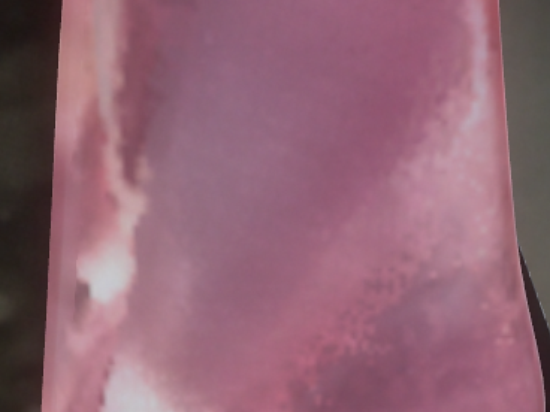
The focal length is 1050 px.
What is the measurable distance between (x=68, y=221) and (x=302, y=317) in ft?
0.12

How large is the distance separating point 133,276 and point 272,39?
0.131 ft

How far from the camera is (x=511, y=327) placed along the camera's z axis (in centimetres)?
15.2

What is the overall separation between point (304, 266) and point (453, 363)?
1.09 inches

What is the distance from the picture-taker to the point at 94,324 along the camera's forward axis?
0.16 meters

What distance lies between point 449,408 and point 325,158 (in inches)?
1.76

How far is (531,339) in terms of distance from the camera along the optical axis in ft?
0.51

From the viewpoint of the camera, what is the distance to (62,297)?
15.5 cm

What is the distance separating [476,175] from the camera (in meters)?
0.14

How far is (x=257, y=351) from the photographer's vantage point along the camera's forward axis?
15.6 cm

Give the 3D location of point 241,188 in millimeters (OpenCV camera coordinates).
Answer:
(-5, -2, 145)

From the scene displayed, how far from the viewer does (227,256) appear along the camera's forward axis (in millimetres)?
149

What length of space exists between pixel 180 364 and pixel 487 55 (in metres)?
0.06

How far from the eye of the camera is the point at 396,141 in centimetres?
14.4

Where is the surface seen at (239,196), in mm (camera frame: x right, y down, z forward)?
(-5, -1, 146)

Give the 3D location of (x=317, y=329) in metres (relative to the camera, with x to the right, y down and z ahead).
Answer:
(0.006, 0.018, 0.154)

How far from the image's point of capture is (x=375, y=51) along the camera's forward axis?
14.0 cm

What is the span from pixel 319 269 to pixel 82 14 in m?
0.05
